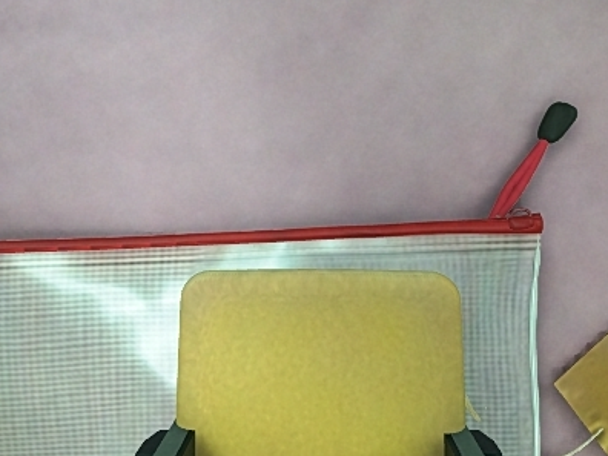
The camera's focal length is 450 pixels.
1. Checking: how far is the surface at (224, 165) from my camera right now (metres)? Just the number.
0.217
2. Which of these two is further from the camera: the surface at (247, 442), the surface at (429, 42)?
surface at (429, 42)
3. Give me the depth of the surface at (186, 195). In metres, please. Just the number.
0.217
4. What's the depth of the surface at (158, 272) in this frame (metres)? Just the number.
0.207
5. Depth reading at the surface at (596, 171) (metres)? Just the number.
0.207
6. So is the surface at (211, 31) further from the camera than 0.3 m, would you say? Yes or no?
no
